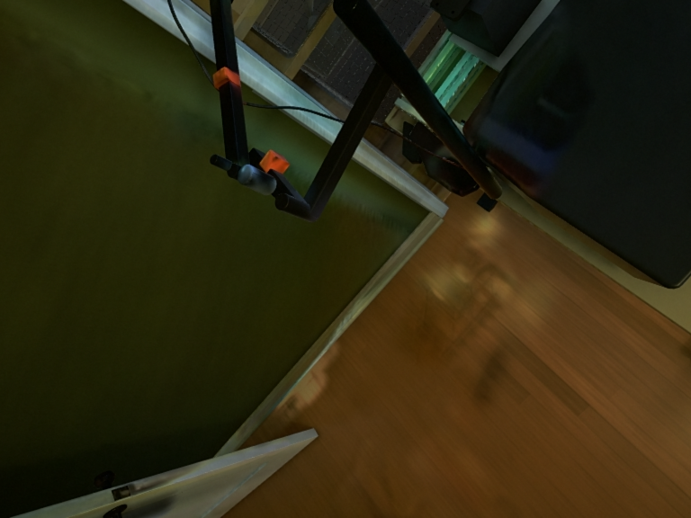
Range to the spot at (355, 153)?
1: 17 inches
2: 49 inches
3: 29 inches
4: 84 inches
2
What's the depth of the spot at (444, 133) in this frame?
1: 26 inches
2: 12 inches
1
How far off is the spot at (640, 198) from whoever took this picture?
1: 15 inches
2: 27 inches
3: 9 inches
4: 5 inches
2
